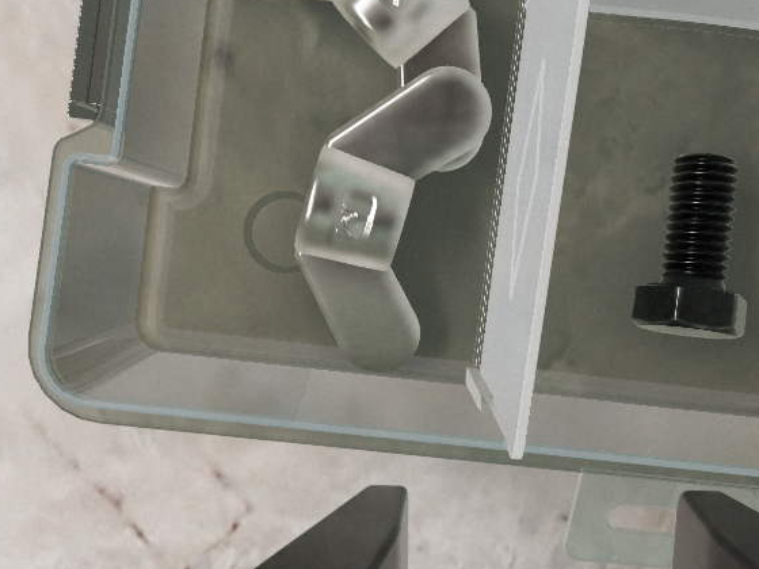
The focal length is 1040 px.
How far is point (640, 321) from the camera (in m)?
0.181
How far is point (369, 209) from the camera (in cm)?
16.9
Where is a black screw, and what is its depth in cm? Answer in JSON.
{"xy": [706, 178], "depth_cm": 18.1}
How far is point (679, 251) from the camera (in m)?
0.181
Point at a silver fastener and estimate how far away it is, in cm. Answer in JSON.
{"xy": [367, 328], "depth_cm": 18.3}
